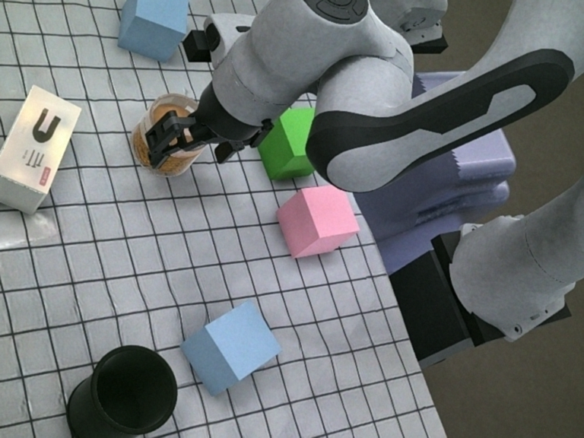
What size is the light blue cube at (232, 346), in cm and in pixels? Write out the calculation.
Real span ≈ 9.8 cm
Edges: (195, 370), (266, 325)
Apparent span = √((266 − 195)² + (370 − 325)²) = 84 px
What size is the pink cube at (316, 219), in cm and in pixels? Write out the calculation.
Real span ≈ 9.6 cm
Edges: (283, 232), (351, 207)
Apparent span = √((351 − 283)² + (232 − 207)²) = 72 px
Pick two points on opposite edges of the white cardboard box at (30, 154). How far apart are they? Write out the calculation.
Real span ≈ 13.6 cm
Edges: (9, 205), (55, 95)
Apparent span = √((55 − 9)² + (205 − 95)²) = 119 px
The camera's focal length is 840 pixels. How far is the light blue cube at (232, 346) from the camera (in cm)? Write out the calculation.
Depth = focal length × real span ÷ apparent span = 840 × 9.8 ÷ 84 = 98.0 cm
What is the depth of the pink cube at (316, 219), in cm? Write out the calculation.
Depth = focal length × real span ÷ apparent span = 840 × 9.6 ÷ 72 = 112.0 cm
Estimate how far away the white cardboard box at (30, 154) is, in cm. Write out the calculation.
Depth = focal length × real span ÷ apparent span = 840 × 13.6 ÷ 119 = 96.0 cm
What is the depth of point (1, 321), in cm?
87.9
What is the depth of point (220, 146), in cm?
104.6
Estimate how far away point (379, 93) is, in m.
0.797
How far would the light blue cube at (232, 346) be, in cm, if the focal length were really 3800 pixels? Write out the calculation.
Depth = focal length × real span ÷ apparent span = 3800 × 9.8 ÷ 84 = 443.3 cm
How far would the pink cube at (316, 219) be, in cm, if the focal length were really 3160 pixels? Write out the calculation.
Depth = focal length × real span ÷ apparent span = 3160 × 9.6 ÷ 72 = 421.3 cm
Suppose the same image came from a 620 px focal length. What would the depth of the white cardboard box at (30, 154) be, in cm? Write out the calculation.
Depth = focal length × real span ÷ apparent span = 620 × 13.6 ÷ 119 = 70.9 cm
